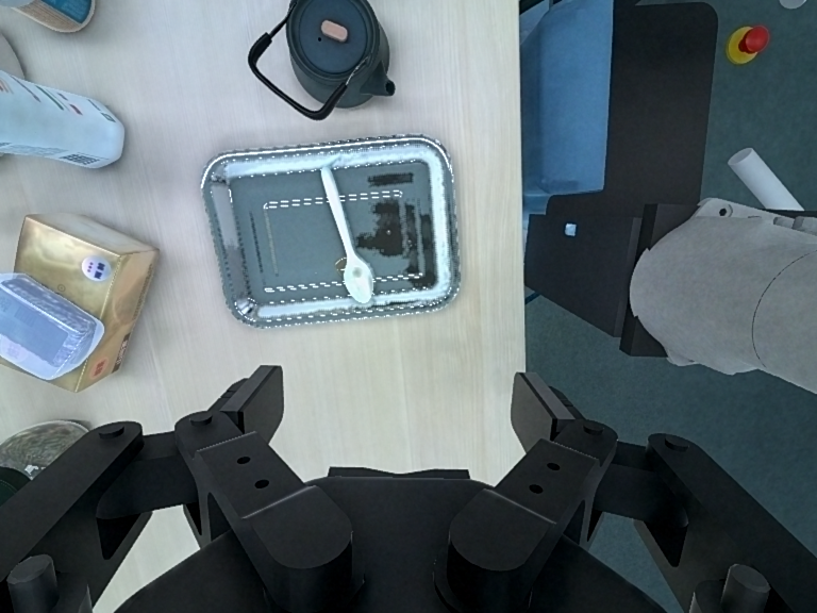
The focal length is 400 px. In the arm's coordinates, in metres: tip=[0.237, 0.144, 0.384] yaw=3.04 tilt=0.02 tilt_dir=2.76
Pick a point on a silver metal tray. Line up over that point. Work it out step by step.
Silver metal tray: at (266, 228)
Where the gripper would land: (395, 269)
Gap right in the image: about -0.141 m
Gap up in the image: about 0.042 m
Image right, in the arm's axes = (cos(yaw), sin(yaw)) = (cos(3.04), sin(3.04)) = (-0.995, 0.101)
Image up, in the arm's axes = (-sin(yaw), cos(yaw)) = (-0.101, -0.995)
Move = gap right * image right + gap up * image up = -0.141 * (-0.995, 0.101) + 0.042 * (-0.101, -0.995) = (0.136, -0.056) m
Target = tip + move = (0.237, 0.144) + (0.136, -0.056) = (0.373, 0.088) m
Length of the move = sqrt(0.136^2 + (-0.056)^2) = 0.147 m
Lined up to begin with (within 0.02 m)? 0.147 >= 0.02, so no
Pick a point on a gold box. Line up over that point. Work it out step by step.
Gold box: at (79, 270)
Where the gripper would land: (395, 269)
Gap right in the image: about -0.294 m
Gap up in the image: about 0.000 m
Image right, in the arm's axes = (cos(yaw), sin(yaw)) = (cos(3.04), sin(3.04)) = (-0.995, 0.101)
Image up, in the arm's axes = (-sin(yaw), cos(yaw)) = (-0.101, -0.995)
Move = gap right * image right + gap up * image up = -0.294 * (-0.995, 0.101) + 0.000 * (-0.101, -0.995) = (0.293, -0.030) m
Target = tip + move = (0.237, 0.144) + (0.293, -0.030) = (0.530, 0.114) m
Length of the move = sqrt(0.293^2 + (-0.030)^2) = 0.295 m
Lined up to begin with (within 0.02 m)? 0.295 >= 0.02, so no
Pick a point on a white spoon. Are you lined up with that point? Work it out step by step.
White spoon: at (361, 278)
Where the gripper would land: (395, 269)
Gap right in the image: about -0.038 m
Gap up in the image: about -0.010 m
Image right, in the arm's axes = (cos(yaw), sin(yaw)) = (cos(3.04), sin(3.04)) = (-0.995, 0.101)
Image up, in the arm's axes = (-sin(yaw), cos(yaw)) = (-0.101, -0.995)
Move = gap right * image right + gap up * image up = -0.038 * (-0.995, 0.101) + (-0.010) * (-0.101, -0.995) = (0.039, 0.006) m
Target = tip + move = (0.237, 0.144) + (0.039, 0.006) = (0.276, 0.150) m
Length of the move = sqrt(0.039^2 + 0.006^2) = 0.039 m
Lined up (within 0.02 m)? 0.039 >= 0.02, so no
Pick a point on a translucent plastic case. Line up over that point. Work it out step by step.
Translucent plastic case: at (51, 343)
Where the gripper would land: (395, 269)
Gap right in the image: about -0.303 m
Gap up in the image: about -0.060 m
Image right, in the arm's axes = (cos(yaw), sin(yaw)) = (cos(3.04), sin(3.04)) = (-0.995, 0.101)
Image up, in the arm's axes = (-sin(yaw), cos(yaw)) = (-0.101, -0.995)
Move = gap right * image right + gap up * image up = -0.303 * (-0.995, 0.101) + (-0.060) * (-0.101, -0.995) = (0.308, 0.029) m
Target = tip + move = (0.237, 0.144) + (0.308, 0.029) = (0.545, 0.173) m
Length of the move = sqrt(0.308^2 + 0.029^2) = 0.309 m
Lined up to begin with (within 0.02 m)? 0.309 >= 0.02, so no
